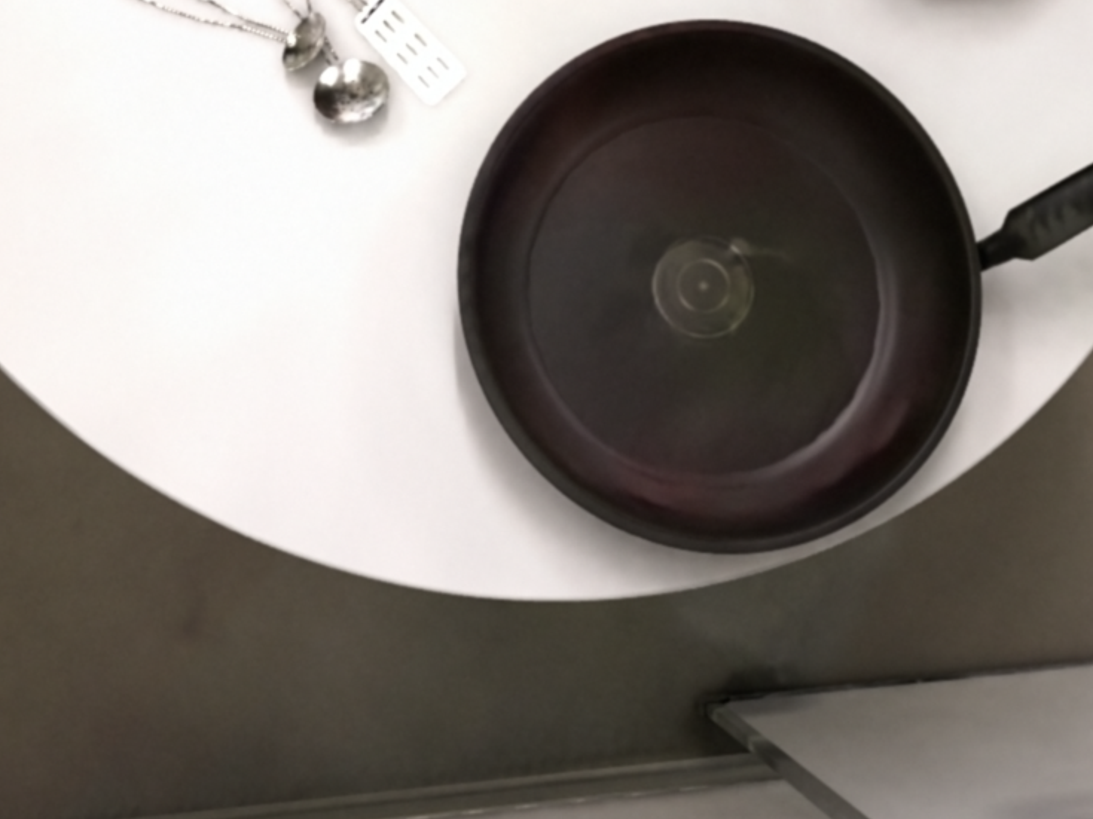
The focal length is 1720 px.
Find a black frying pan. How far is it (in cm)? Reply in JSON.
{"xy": [753, 248], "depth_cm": 106.6}
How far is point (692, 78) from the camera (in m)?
1.060
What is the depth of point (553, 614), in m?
1.743
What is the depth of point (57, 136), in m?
0.996
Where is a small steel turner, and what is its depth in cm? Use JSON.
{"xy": [378, 5], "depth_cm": 104.2}
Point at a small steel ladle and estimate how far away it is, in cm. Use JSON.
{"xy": [296, 49], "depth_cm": 102.8}
